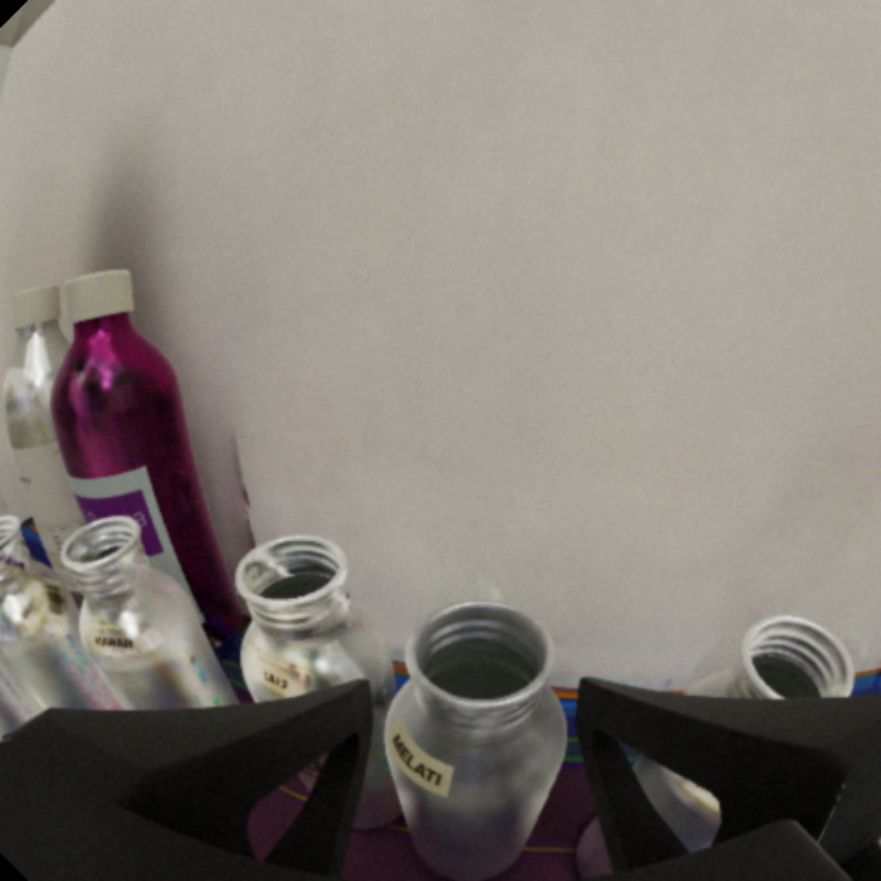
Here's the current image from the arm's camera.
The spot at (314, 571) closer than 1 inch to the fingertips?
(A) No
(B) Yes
(A)
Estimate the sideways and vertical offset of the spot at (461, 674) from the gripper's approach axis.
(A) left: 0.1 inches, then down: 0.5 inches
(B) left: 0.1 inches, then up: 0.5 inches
(A)
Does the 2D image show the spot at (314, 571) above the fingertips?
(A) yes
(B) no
(A)
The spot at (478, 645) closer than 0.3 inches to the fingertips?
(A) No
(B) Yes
(A)
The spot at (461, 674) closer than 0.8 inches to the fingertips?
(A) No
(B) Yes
(A)
